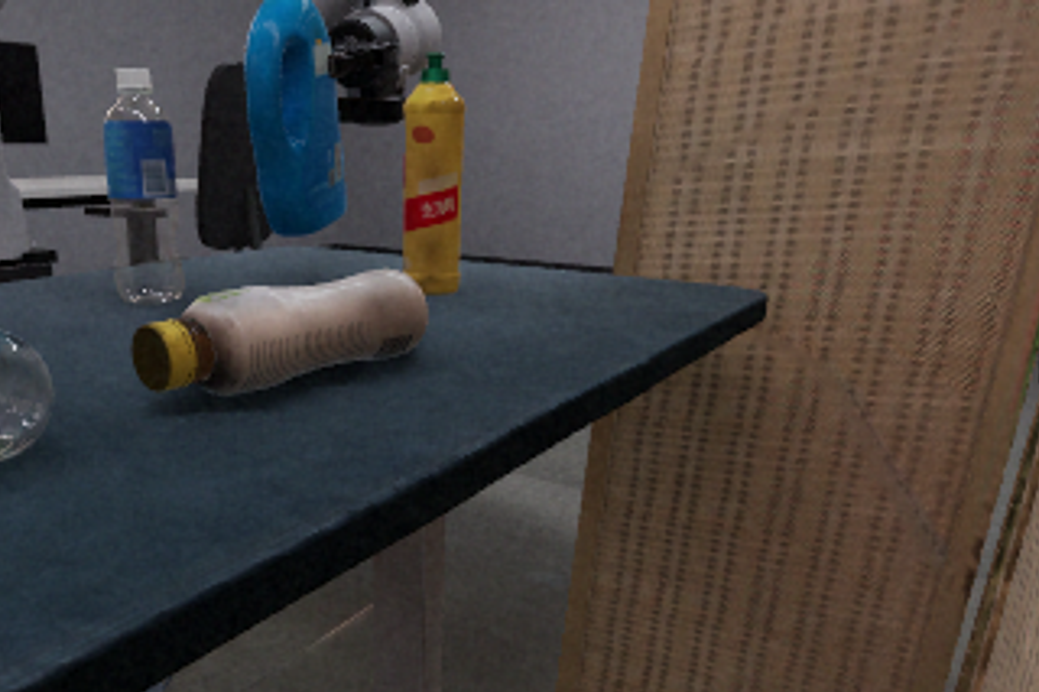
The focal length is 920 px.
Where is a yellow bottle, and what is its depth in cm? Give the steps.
Pixel: (436, 186)
Edge pixels: (433, 84), (433, 295)
Span in the image = 295 − 84 = 211 px
Actual span ≈ 20.3 cm
Distance = focal length × actual span ÷ span in the image = 920 × 20.3 ÷ 211 = 88.5 cm
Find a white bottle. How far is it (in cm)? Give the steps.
Pixel: (225, 342)
Edge pixels: (296, 286), (313, 369)
Span in the image = √((313 − 296)² + (369 − 286)²) = 85 px
Actual span ≈ 5.5 cm
Distance = focal length × actual span ÷ span in the image = 920 × 5.5 ÷ 85 = 59.5 cm
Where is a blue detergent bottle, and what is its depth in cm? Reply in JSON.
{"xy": [277, 30], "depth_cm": 87.9}
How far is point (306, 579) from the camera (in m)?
0.380
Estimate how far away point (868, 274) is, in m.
0.985
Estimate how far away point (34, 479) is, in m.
0.435
